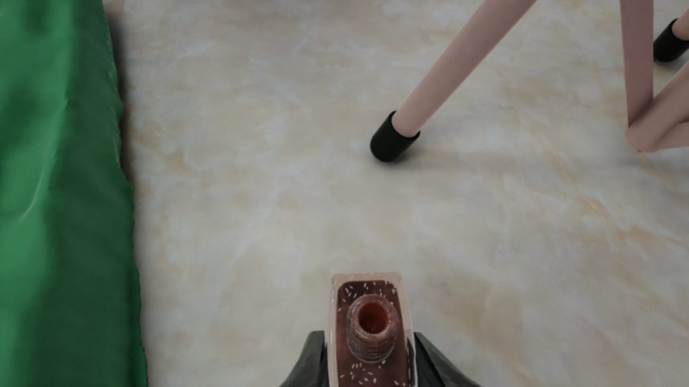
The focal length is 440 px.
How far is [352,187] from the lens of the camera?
242 millimetres

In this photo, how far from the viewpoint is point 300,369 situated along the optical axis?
0.096m

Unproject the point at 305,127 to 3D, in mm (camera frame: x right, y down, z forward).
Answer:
(-23, -39, 264)

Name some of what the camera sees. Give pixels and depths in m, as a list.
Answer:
- small bottle [363, 353]: 0.100 m

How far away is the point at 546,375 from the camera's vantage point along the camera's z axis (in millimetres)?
193

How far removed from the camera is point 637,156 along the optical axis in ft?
0.854

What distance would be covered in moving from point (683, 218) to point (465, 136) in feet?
0.403

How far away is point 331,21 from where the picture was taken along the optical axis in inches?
12.54

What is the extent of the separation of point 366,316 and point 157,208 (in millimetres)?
165

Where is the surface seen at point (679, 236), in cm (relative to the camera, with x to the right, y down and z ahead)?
(17.6, 2.2, 23.2)

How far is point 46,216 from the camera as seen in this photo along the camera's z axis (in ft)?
0.545

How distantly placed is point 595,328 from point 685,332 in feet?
0.137

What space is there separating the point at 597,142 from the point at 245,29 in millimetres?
241

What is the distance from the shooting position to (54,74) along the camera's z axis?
219mm

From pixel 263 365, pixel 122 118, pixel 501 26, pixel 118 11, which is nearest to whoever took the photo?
pixel 501 26

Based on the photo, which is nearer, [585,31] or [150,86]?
[150,86]

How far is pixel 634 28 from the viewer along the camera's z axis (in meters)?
0.179
